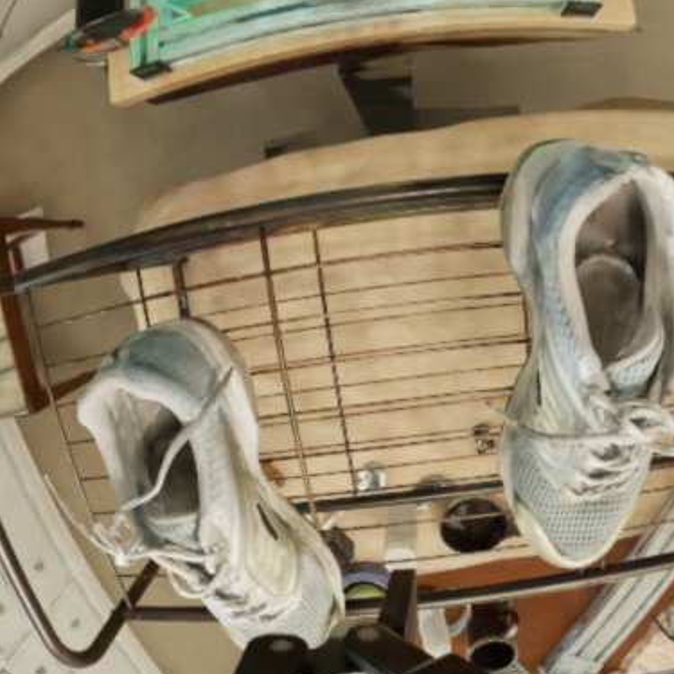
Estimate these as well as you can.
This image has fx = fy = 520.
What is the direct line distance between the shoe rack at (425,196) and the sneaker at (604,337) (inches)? Straight line: 5.2 inches.
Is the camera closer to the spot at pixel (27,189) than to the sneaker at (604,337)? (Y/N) N
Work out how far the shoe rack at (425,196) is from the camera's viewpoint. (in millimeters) Close to 293 millimeters.
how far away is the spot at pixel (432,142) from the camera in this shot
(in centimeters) 58.4 centimeters, roughly.
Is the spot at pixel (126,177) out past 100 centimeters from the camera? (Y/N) Y
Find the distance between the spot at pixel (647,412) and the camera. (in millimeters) I'd estimate 179 millimeters.
